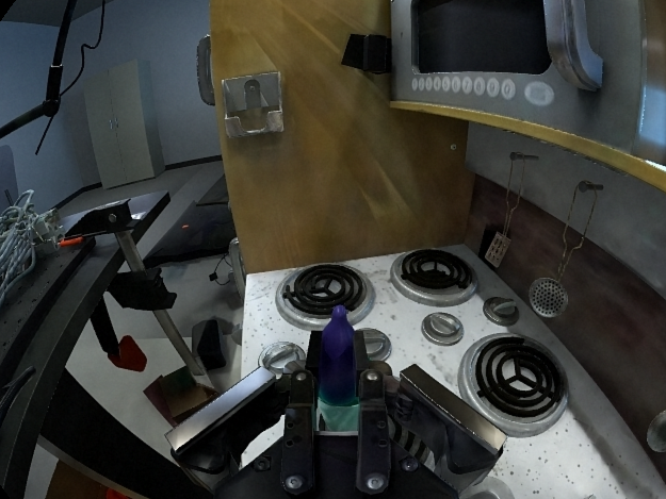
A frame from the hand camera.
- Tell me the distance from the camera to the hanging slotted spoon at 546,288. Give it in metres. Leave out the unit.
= 0.239
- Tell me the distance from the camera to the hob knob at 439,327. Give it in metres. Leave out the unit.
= 0.304
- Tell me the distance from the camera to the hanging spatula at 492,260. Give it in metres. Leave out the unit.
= 0.319
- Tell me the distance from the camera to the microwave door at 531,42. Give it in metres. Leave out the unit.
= 0.117
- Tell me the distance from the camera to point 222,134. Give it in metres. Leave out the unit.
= 0.322
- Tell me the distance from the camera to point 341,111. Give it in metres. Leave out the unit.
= 0.337
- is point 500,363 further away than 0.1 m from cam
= Yes.
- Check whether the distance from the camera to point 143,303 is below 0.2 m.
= No.
